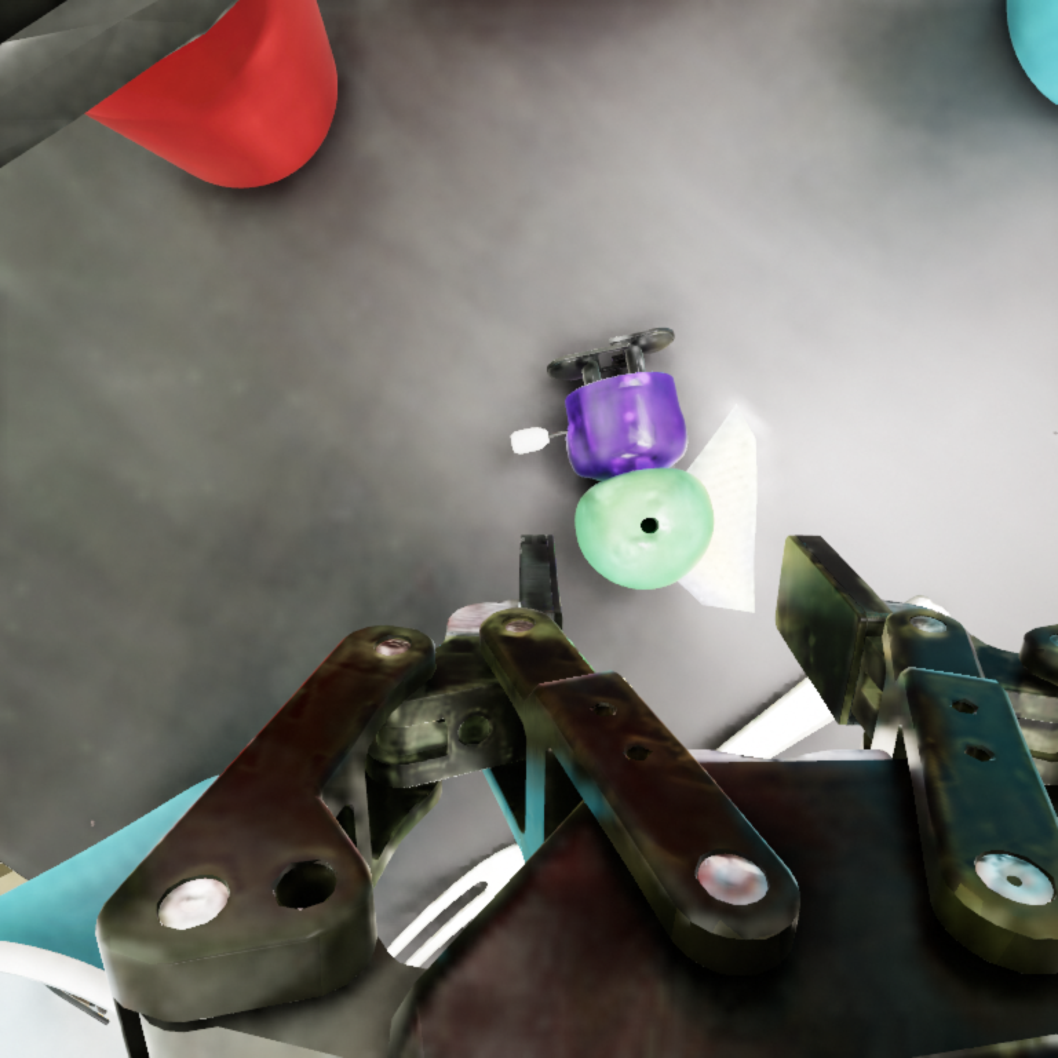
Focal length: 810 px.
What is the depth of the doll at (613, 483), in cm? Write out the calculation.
Actual span ≈ 6.1 cm
Opposite edges: (584, 351), (637, 589)
Span in pixels = √((637 - 584)² + (589 - 351)²) = 244 px
Depth = focal length · actual span / span in pixels = 810 · 6.1 / 244 = 20.2 cm
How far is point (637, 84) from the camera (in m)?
0.213
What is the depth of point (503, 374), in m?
0.217
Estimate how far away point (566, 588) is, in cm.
22.0
